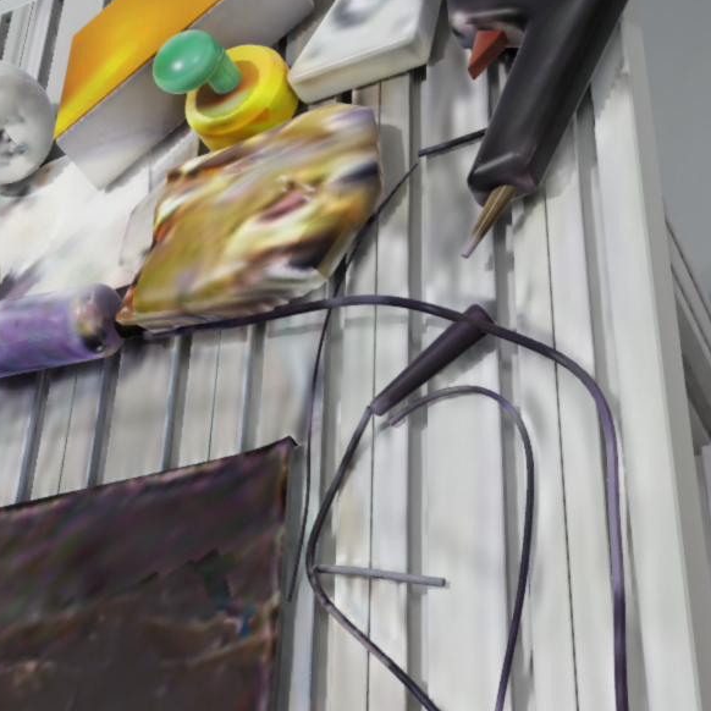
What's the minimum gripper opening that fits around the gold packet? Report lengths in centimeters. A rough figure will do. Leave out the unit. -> 14
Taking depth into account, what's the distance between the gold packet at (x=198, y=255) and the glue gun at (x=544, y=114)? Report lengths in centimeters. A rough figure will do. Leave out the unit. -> 18
